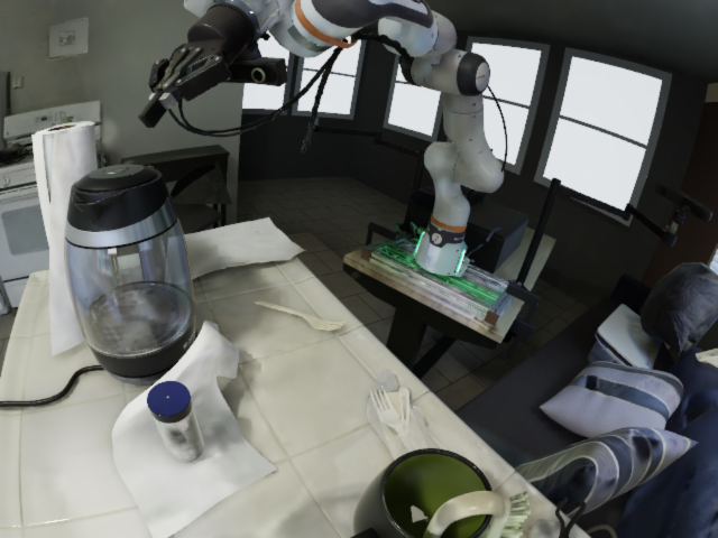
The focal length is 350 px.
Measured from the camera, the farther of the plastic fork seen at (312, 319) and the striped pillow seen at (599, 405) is the striped pillow.
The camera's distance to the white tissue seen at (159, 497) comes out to 24.5 centimeters.
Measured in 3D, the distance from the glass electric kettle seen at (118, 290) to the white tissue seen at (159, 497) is 20.4 centimeters.
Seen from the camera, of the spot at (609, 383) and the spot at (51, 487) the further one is the spot at (609, 383).
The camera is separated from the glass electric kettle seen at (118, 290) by 28.3 centimeters.
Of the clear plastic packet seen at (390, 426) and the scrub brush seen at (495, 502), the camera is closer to the scrub brush.
